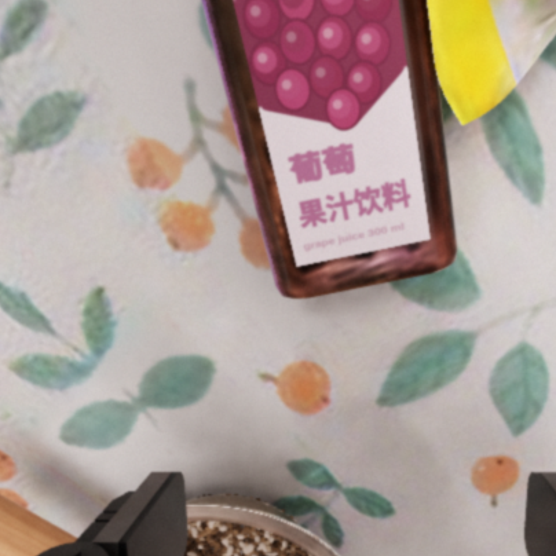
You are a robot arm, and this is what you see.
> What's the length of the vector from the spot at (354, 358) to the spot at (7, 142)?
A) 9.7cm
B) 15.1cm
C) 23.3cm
B)
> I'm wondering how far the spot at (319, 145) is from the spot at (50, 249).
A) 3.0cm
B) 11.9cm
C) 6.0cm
B)
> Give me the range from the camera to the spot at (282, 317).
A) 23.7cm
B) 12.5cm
A)
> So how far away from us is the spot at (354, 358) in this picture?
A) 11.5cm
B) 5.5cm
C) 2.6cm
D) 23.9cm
D)
